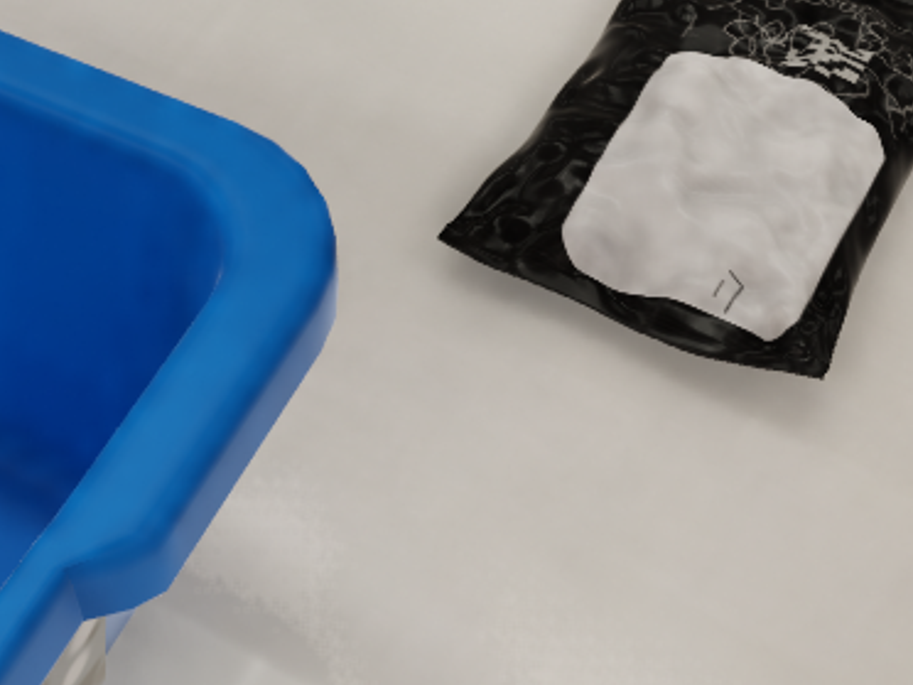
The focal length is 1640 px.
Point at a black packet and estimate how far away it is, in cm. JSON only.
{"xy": [678, 227], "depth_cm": 32.4}
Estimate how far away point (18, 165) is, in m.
0.254
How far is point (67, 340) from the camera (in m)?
0.276
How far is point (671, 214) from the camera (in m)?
0.325
